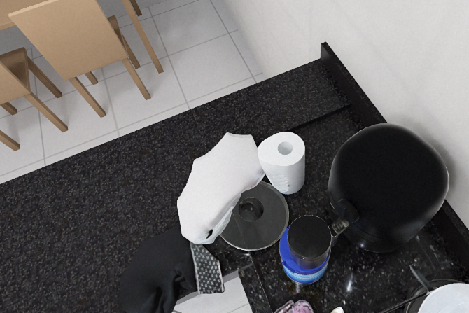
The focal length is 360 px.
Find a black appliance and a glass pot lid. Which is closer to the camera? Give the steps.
Black appliance: pixel (386, 192), depth ≈ 78.3 cm
Glass pot lid: pixel (269, 209), depth ≈ 107.5 cm
Depths: 78.3 < 107.5
Answer: black appliance
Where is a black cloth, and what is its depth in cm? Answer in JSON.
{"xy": [162, 284], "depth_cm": 99.5}
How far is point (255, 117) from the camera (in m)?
1.268
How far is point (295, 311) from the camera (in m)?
0.908
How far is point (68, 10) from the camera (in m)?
1.828
